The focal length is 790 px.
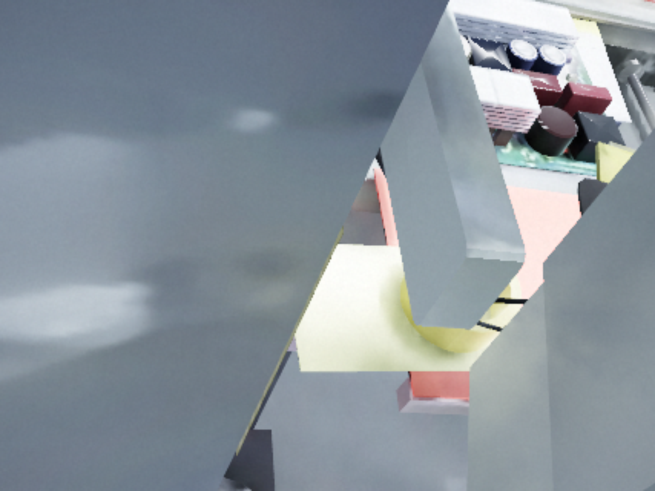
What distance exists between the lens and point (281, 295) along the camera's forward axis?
49.4 cm

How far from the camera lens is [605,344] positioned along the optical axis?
0.899ft

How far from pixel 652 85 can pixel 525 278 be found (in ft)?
2.101

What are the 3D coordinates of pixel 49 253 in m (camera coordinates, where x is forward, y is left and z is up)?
(0.437, 0.154, -0.005)

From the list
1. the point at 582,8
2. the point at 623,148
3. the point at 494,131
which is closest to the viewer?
the point at 623,148

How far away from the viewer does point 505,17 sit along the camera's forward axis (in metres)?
0.916

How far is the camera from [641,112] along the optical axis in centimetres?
119.0

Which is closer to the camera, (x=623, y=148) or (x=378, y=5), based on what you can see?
(x=378, y=5)

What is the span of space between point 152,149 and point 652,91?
105.7cm

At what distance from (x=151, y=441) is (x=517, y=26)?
612 mm

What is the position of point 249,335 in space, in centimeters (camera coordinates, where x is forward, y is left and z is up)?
(52.9, 5.2, -6.0)

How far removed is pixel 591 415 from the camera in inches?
10.61

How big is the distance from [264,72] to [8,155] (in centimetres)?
13.0

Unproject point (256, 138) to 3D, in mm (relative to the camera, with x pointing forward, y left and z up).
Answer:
(381, 34, 51)

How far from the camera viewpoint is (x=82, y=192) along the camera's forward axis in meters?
0.400

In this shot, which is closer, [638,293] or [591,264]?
[638,293]

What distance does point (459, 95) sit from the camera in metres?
0.394

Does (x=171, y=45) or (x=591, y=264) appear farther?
(x=171, y=45)

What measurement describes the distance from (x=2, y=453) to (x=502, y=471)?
46.1cm

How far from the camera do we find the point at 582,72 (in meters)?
1.011

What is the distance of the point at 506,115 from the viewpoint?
0.824 metres

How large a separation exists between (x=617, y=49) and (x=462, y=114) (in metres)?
0.895

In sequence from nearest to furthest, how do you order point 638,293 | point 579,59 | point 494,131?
point 638,293, point 494,131, point 579,59
